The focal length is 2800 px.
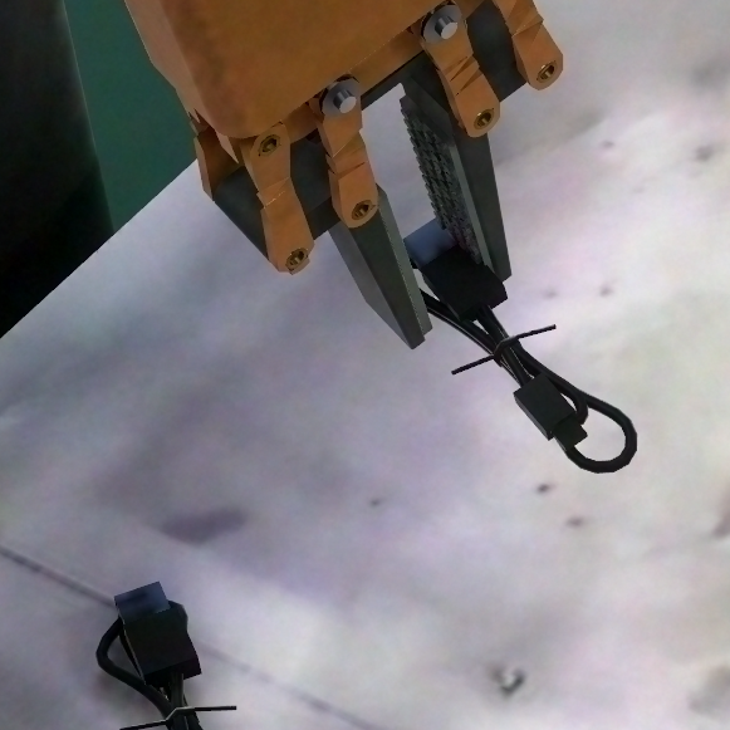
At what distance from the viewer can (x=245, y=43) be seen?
578 millimetres

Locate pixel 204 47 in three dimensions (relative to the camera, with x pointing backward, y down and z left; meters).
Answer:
(-0.574, -0.065, 0.033)

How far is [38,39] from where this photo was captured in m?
0.859

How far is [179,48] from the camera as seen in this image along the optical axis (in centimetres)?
58.0

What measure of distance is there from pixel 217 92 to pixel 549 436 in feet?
0.475

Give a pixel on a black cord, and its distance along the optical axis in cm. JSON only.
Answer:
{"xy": [460, 307], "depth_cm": 70.4}

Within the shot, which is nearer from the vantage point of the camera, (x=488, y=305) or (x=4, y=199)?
(x=488, y=305)

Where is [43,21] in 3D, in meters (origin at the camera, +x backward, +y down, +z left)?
(-0.862, -0.105, 0.098)

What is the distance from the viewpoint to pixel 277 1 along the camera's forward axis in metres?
0.575

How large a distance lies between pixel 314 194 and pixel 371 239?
0.085 ft

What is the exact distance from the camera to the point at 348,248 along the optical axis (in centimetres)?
68.3

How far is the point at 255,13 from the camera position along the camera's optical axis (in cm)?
57.3

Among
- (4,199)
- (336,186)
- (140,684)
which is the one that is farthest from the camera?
(4,199)

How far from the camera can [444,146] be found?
0.667 metres

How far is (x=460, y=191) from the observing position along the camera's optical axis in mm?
682
